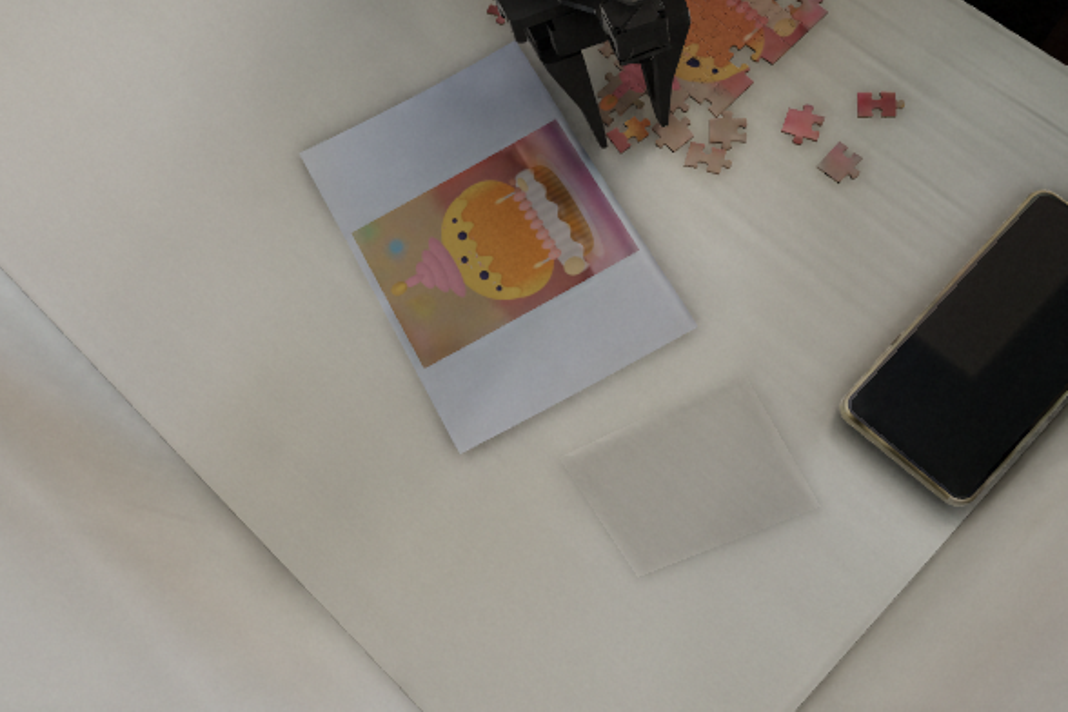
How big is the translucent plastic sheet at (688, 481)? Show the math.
Actual size ≈ 10.5 cm
Opposite edges: (601, 523), (780, 439)
Apparent size = √((780 - 601)² + (523 - 439)²) = 198 px
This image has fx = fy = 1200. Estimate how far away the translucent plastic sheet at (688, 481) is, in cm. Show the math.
Distance = focal length × actual size / apparent size = 1200 × 10.5 / 198 = 63.6 cm
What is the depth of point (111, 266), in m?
0.746
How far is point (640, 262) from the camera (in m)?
0.678
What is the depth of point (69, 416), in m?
0.555
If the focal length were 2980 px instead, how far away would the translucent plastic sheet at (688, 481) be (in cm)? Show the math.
Distance = focal length × actual size / apparent size = 2980 × 10.5 / 198 = 158.0 cm
